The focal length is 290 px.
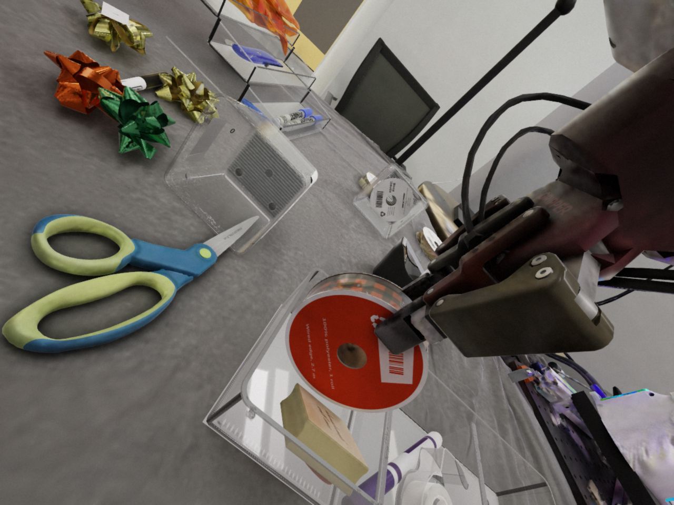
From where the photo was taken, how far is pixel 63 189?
0.661 feet

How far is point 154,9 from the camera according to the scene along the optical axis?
0.451 m

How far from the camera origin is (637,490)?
0.457 meters

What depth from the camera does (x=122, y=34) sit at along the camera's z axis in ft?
1.010

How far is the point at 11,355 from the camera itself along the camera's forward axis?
5.48 inches

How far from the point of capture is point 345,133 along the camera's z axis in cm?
77.9

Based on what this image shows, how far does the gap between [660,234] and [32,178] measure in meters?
0.326

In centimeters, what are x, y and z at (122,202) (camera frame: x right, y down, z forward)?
(-16.5, -3.8, 22.7)

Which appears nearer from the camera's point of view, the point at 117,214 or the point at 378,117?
the point at 117,214

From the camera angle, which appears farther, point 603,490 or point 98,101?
point 603,490

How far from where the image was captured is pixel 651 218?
0.100 meters

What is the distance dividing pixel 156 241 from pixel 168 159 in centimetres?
10.3

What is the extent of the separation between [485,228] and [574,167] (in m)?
0.047

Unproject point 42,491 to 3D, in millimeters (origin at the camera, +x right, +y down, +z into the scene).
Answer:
(-125, 101, 125)

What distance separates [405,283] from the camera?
408 millimetres

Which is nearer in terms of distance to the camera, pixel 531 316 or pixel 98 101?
pixel 531 316

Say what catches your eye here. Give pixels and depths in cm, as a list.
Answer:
- green gift bow [133, 114]: 24.1 cm
- clear small tray [235, 138]: 29.1 cm
- clear tape dispenser [438, 458]: 24.3 cm
- plaid ribbon spool [347, 350]: 21.4 cm

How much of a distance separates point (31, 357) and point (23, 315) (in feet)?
0.069
